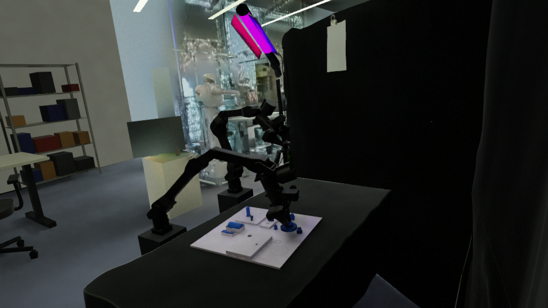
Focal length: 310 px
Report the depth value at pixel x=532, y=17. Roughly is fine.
Roughly 75 centimeters
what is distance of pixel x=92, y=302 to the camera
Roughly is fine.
Roughly 95 centimeters
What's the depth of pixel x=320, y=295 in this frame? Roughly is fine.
Roughly 98 centimeters
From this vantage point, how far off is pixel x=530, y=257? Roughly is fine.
Roughly 59 centimeters
